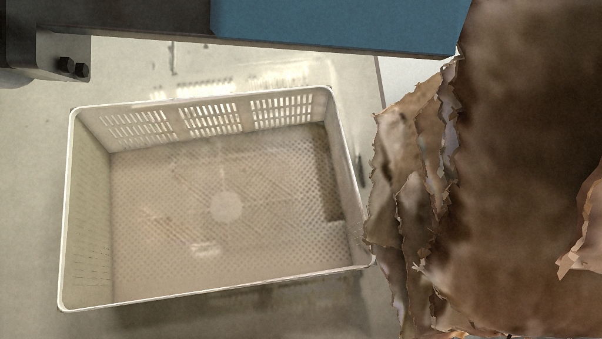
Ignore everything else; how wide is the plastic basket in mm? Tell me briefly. The plastic basket has a width of 618 mm.
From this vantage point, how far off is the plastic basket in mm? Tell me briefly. In this image, the depth of the plastic basket is roughly 989 mm.
